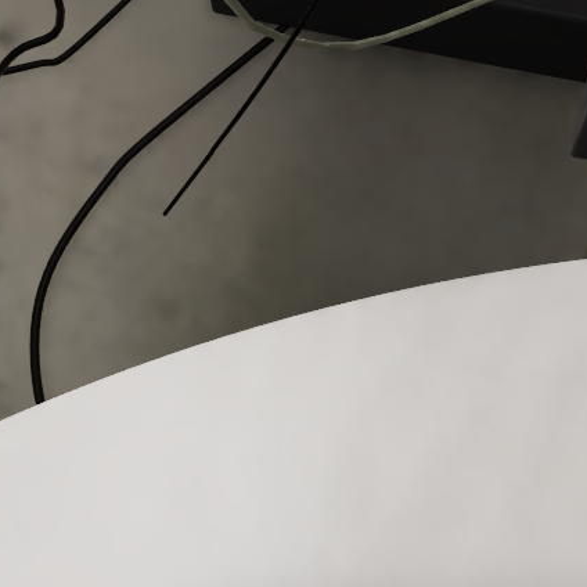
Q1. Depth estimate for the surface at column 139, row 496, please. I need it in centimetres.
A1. 27.8 cm.

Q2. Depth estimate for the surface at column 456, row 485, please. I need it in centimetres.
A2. 27.5 cm.

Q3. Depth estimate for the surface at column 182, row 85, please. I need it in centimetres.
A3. 121.5 cm.

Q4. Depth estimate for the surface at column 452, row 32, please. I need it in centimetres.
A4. 117.4 cm.

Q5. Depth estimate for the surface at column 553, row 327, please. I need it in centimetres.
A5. 29.0 cm.

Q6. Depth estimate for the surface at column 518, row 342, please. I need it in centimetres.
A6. 28.9 cm.

